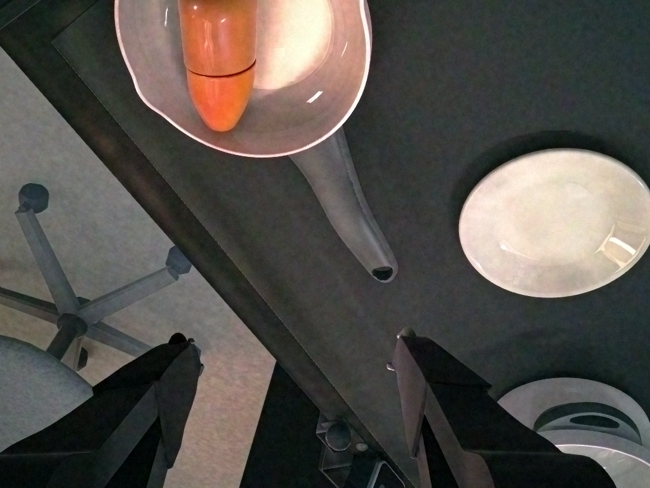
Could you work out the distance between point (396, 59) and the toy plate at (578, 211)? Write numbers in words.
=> one hundred twenty-seven millimetres
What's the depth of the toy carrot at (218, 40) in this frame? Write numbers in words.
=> two hundred eighty millimetres
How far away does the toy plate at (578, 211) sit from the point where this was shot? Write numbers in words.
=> three hundred forty-six millimetres
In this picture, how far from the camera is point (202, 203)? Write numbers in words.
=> three hundred ninety millimetres
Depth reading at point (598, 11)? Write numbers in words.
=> two hundred eighty-three millimetres
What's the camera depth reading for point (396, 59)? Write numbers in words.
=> three hundred twelve millimetres
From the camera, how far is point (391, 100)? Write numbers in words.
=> three hundred twenty-seven millimetres
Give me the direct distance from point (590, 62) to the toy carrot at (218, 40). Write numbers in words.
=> one hundred sixty-seven millimetres
